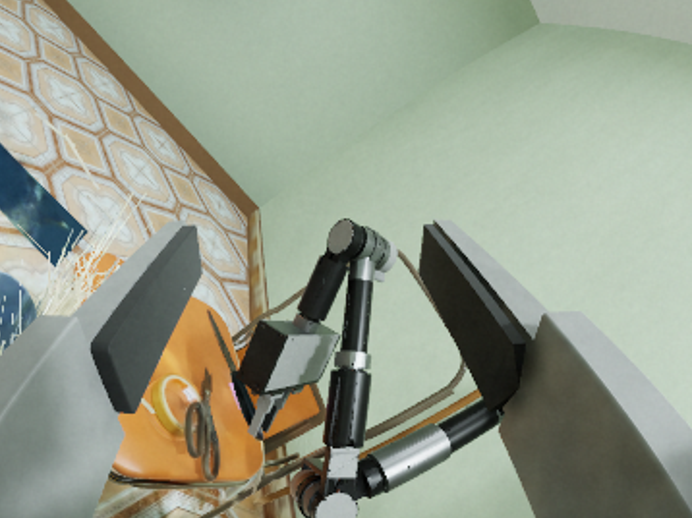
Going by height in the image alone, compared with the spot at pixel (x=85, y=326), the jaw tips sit higher.
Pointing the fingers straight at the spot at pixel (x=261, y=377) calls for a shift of 60 millimeters to the left and 277 millimeters down.
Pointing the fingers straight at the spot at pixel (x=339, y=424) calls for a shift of 32 millimeters to the right and 322 millimeters down.
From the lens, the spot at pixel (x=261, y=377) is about 452 millimeters away.
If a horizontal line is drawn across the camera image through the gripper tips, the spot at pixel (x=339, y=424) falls below it.
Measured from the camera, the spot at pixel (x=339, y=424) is 444 millimeters away.
